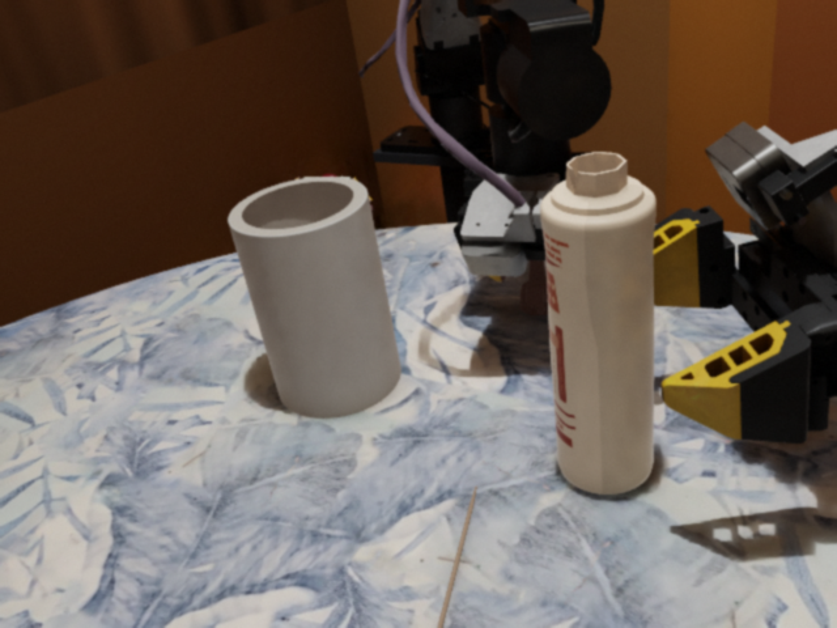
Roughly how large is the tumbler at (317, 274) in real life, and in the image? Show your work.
Real size ≈ 17.5 cm
Endpoints: (290, 180), (358, 411)
Apparent size = √((358 − 290)² + (411 − 180)²) = 241 px
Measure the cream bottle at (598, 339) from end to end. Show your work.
Real size ≈ 19.8 cm
Endpoints: (598, 151), (598, 494)
Apparent size = 494 − 151 = 343 px
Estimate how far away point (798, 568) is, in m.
0.405
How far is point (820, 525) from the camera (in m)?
0.426
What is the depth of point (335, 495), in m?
0.501
